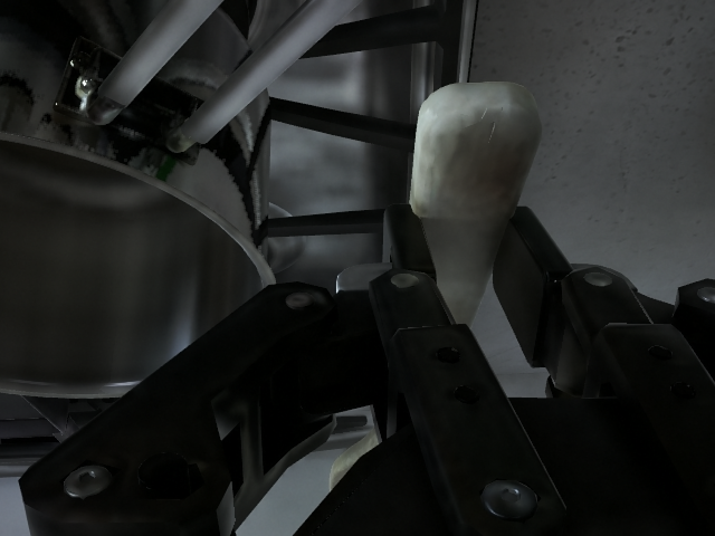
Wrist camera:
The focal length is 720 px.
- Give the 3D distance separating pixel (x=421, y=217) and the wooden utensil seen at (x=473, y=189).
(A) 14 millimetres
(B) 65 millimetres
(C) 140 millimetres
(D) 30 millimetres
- A
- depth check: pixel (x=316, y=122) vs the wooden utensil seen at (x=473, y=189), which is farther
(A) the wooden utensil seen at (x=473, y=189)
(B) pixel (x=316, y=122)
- B
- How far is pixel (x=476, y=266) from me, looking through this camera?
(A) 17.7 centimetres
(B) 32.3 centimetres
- A
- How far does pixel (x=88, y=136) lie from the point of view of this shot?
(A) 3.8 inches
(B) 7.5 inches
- B
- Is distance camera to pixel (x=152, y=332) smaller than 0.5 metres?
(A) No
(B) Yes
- B
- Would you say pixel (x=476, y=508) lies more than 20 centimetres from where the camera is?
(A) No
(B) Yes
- A
